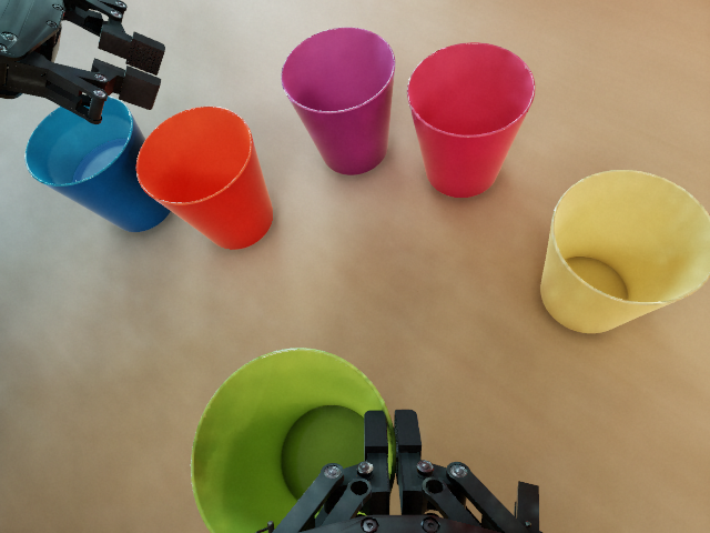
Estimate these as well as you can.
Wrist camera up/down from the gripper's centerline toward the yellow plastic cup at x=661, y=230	up
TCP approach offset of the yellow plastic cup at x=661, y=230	10.8 cm
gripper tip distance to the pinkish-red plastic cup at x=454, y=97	24.2 cm
